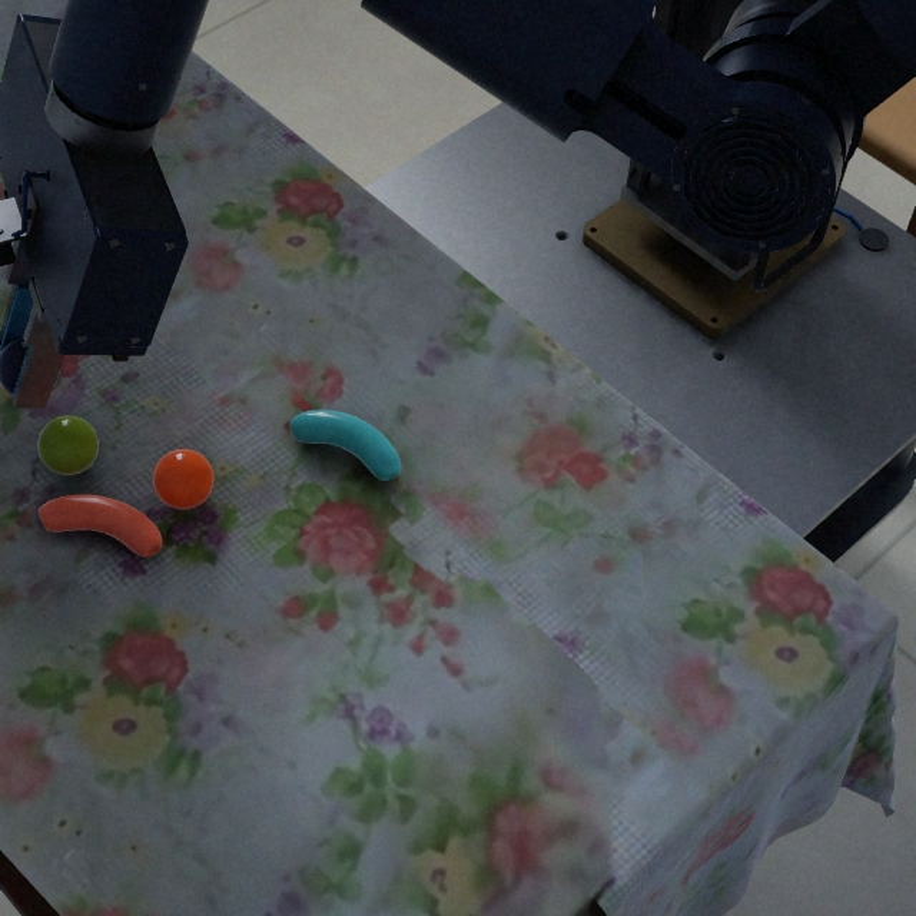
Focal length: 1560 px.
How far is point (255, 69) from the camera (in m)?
2.191
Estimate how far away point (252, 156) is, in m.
1.029
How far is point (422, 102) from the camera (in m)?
2.163
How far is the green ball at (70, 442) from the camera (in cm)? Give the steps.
Physical span ≈ 3.3 cm
Endpoints: (47, 466), (89, 423)
Span in pixels = √((89 − 47)² + (466 − 423)²) = 60 px
Distance = focal length × physical span ÷ span in pixels = 1560 × 3.3 ÷ 60 = 85.8 cm
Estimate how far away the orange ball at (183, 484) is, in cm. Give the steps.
Physical span ≈ 3.2 cm
Endpoints: (183, 449), (183, 509)
Span in pixels = 509 − 449 = 60 px
Distance = focal length × physical span ÷ span in pixels = 1560 × 3.2 ÷ 60 = 83.2 cm
